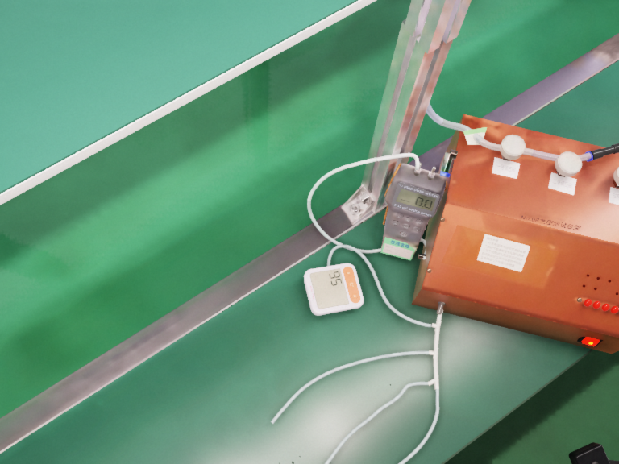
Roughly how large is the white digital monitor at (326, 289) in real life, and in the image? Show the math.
Real span ≈ 8.0 cm
Endpoints: (307, 293), (359, 283)
Span in the image = √((359 - 307)² + (293 - 283)²) = 53 px
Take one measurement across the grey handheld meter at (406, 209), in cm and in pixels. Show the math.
Real span ≈ 6.8 cm
Endpoints: (385, 200), (429, 219)
Span in the image = √((429 - 385)² + (219 - 200)²) = 48 px
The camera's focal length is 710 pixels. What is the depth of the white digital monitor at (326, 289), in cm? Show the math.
Depth = focal length · real span / span in the image = 710 · 8.0 / 53 = 107.2 cm
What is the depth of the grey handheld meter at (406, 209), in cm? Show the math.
Depth = focal length · real span / span in the image = 710 · 6.8 / 48 = 100.6 cm
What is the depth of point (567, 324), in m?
0.971
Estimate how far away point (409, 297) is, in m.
1.064
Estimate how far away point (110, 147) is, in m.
1.141
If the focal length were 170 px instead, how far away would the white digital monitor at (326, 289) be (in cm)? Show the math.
Depth = focal length · real span / span in the image = 170 · 8.0 / 53 = 25.7 cm
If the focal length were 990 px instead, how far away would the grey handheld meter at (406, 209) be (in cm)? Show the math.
Depth = focal length · real span / span in the image = 990 · 6.8 / 48 = 140.2 cm
